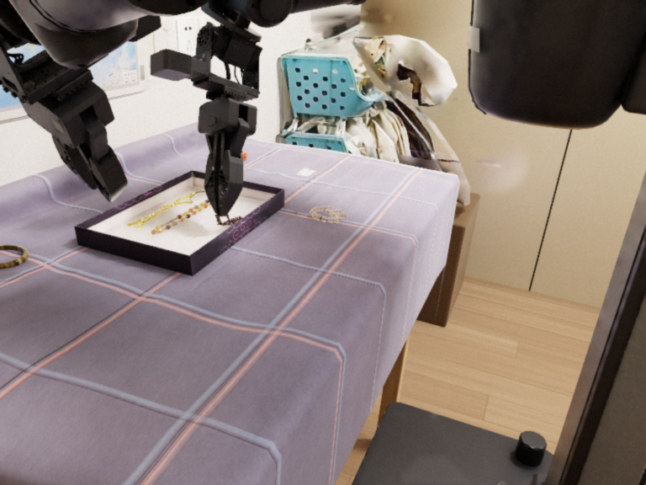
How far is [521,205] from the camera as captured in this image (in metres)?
2.36

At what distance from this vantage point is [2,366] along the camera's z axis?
1.892ft

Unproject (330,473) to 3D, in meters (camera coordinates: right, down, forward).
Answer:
(0.009, 0.286, 0.724)

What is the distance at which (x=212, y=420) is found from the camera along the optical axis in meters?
0.54

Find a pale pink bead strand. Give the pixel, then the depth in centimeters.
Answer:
(341, 215), 101.0 centimeters

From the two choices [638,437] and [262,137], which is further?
[262,137]

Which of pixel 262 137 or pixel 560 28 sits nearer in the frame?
pixel 560 28

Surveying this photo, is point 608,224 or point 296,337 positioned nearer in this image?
point 296,337

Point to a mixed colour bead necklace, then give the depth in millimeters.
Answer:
[197,207], 990 millimeters

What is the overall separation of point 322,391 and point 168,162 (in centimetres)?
74.7

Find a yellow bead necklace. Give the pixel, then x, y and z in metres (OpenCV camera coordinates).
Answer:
(138, 223), at (-0.286, -0.029, 0.904)

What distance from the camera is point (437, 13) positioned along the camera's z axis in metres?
2.22

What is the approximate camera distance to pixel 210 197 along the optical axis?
2.982 feet

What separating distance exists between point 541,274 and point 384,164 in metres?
1.38

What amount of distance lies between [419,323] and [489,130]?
0.81 m

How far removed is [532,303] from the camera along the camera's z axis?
2376mm

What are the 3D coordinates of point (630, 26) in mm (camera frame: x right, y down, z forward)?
(293, -206, 556)

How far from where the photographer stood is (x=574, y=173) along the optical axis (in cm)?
224.2

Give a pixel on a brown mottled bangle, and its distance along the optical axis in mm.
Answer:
[9,247], 803 mm

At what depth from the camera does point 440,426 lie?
1.25m

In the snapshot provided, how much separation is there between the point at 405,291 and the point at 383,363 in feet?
0.40
